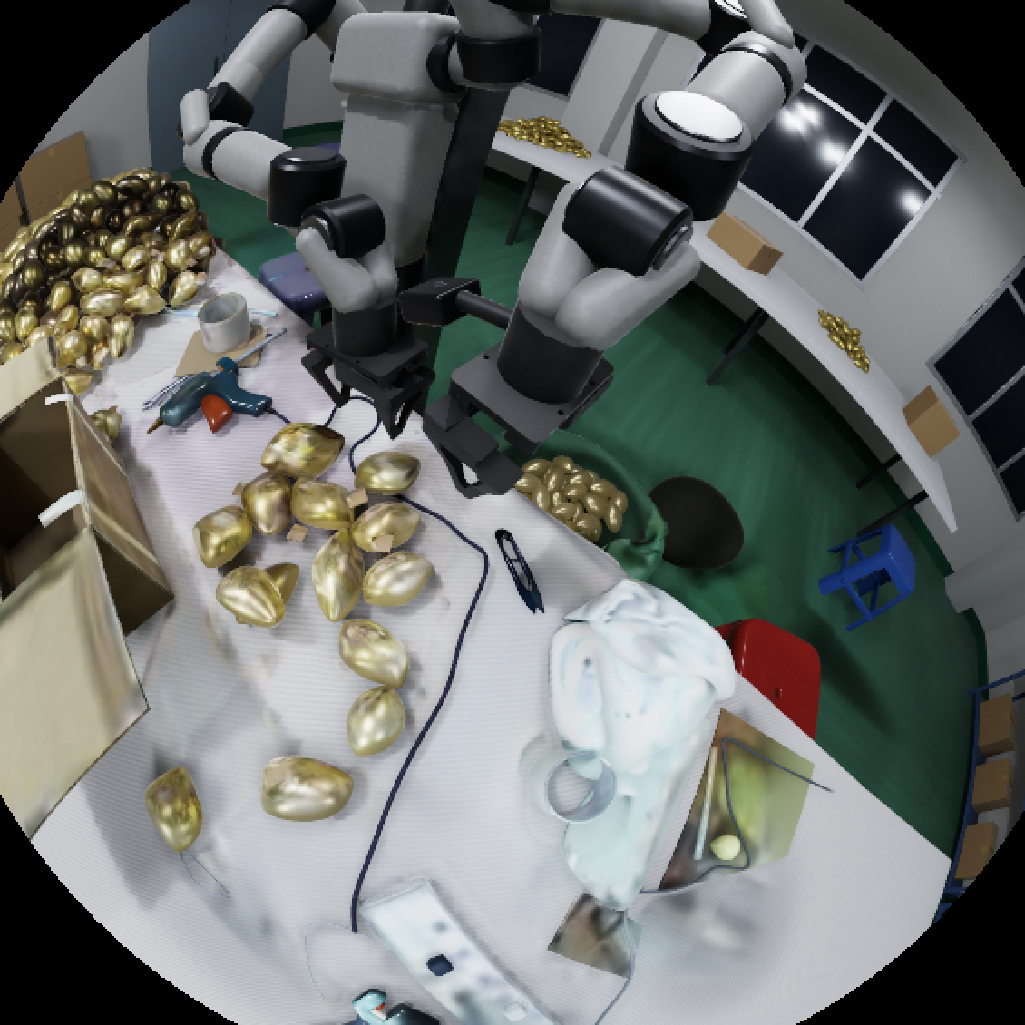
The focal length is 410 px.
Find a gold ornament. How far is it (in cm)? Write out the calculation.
Location: (390, 476)
Endpoints: (357, 467), (417, 477)
Apparent size = √((417 - 357)² + (477 - 467)²) = 61 px
True size ≈ 7.4 cm
Distance = focal length · true size / apparent size = 410 · 7.4 / 61 = 49.7 cm
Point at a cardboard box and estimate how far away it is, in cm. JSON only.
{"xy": [95, 583], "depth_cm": 18.6}
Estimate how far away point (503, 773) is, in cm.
36.9
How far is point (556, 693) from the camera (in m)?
0.411
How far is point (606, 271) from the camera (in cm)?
18.0
